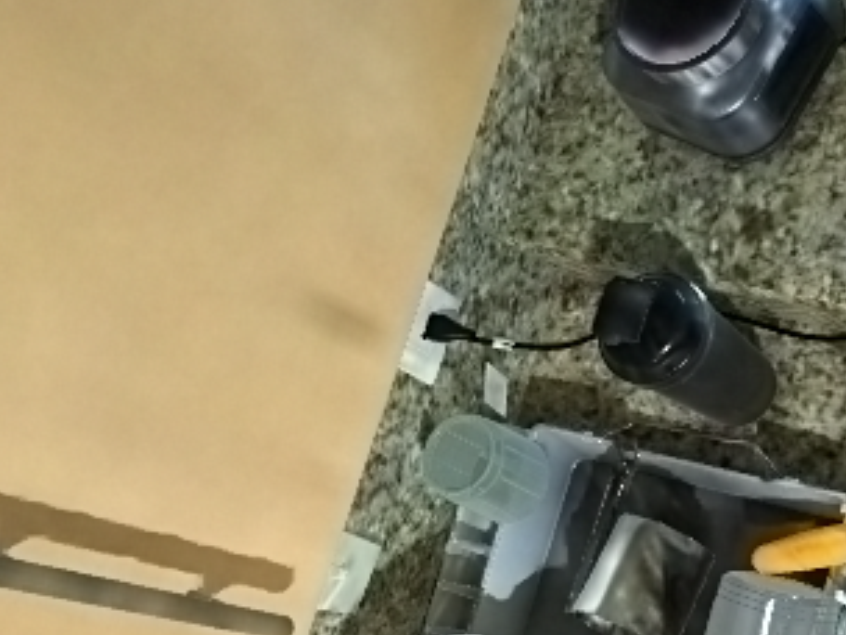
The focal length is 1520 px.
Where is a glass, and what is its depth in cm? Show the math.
Pixel: (474, 463)
Edge pixels: (428, 439), (545, 497)
Span in pixels = √((545 − 428)² + (497 − 439)²) = 131 px
Actual span ≈ 11.3 cm
Distance = focal length × actual span / span in pixels = 1520 × 11.3 / 131 = 131.1 cm
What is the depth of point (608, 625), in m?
1.25
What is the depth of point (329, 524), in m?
0.78
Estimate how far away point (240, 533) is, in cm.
73.1
